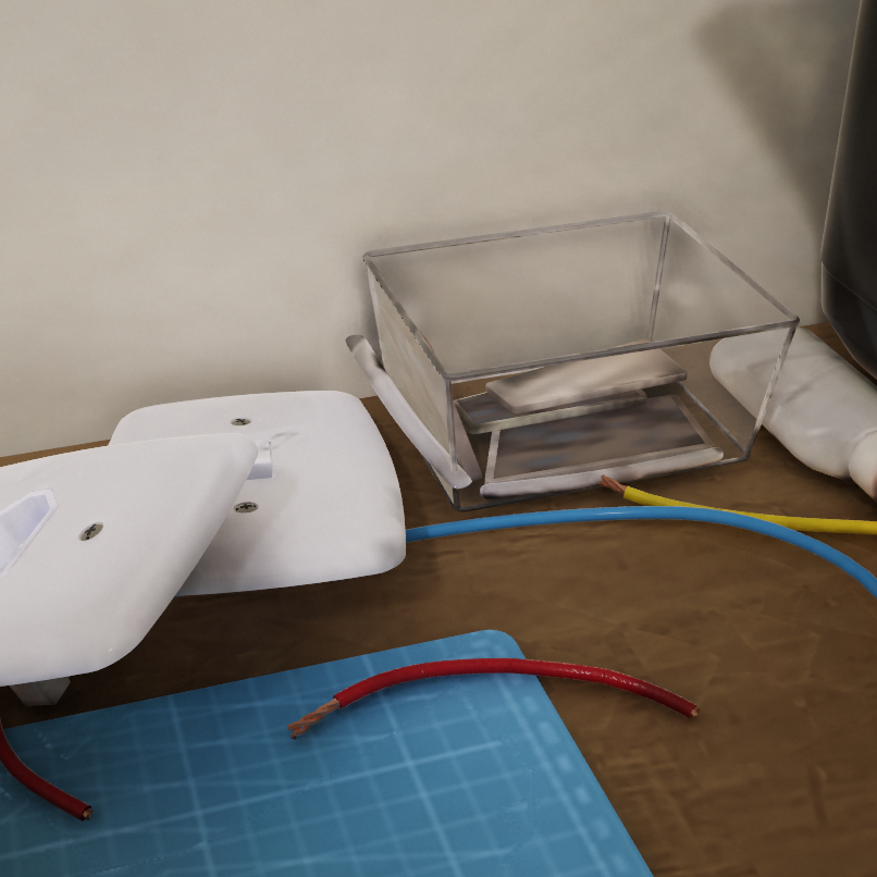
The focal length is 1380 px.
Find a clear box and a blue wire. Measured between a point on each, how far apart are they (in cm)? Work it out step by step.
Clear box: pixel (497, 318), depth ≈ 47.4 cm
Blue wire: pixel (566, 518), depth ≈ 40.4 cm
Gap in the image plane ≈ 6.3 cm
Depth gap = 47.4 - 40.4 = 7.0 cm
Distance = √(gap in the image plane² + depth gap²) = √(6.3² + 7.0²) = 9.4 cm
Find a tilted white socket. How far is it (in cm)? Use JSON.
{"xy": [45, 591], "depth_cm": 30.9}
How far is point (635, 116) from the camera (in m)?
0.46
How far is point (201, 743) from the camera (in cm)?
33.1
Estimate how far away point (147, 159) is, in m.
0.42
